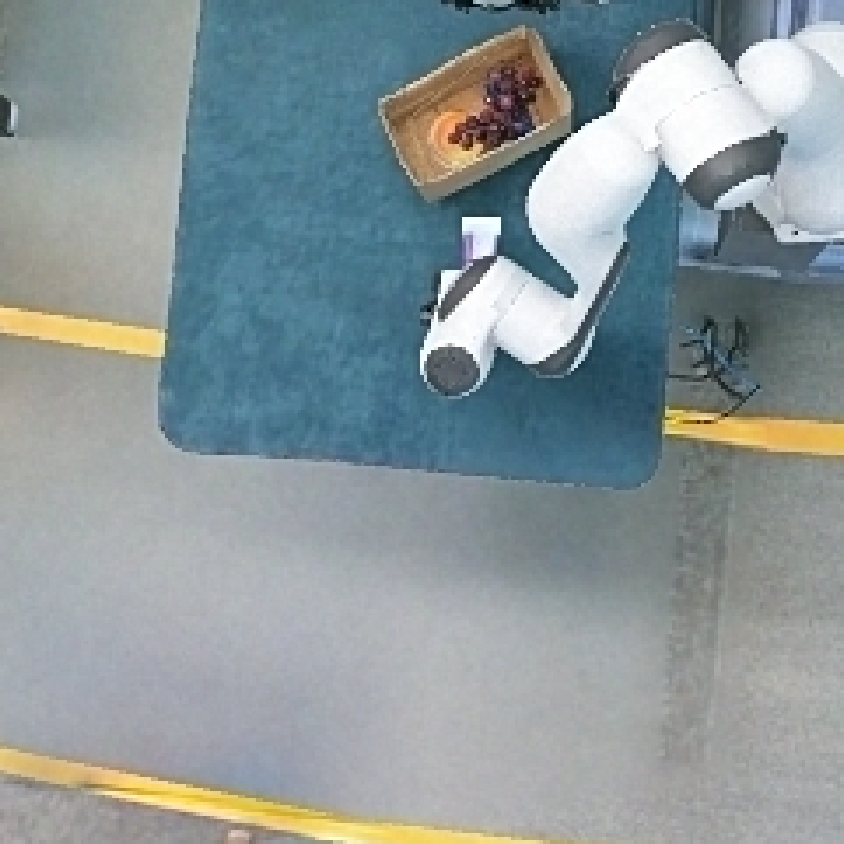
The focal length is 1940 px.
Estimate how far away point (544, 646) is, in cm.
342.4
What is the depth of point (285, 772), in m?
3.496
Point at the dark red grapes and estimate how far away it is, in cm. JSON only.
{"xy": [520, 96], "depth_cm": 268.2}
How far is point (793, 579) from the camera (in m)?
3.351
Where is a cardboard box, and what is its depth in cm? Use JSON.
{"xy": [471, 78], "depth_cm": 274.9}
